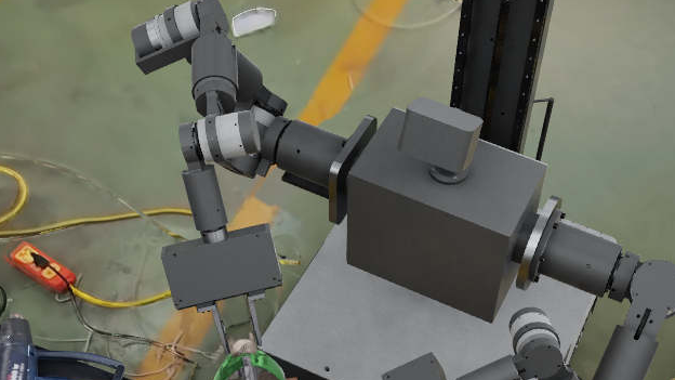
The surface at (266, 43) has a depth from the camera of 10.1 ft.
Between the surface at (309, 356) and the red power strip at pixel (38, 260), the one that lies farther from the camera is the red power strip at pixel (38, 260).
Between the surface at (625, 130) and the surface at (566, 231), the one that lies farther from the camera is the surface at (625, 130).
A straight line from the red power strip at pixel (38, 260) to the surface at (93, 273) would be 0.4 ft long.
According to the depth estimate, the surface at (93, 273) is 8.4 ft from the camera.
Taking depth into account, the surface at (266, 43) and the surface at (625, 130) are 3.3 ft apart.
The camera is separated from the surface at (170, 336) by 8.1 ft.
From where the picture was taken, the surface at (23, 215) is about 8.8 ft away.
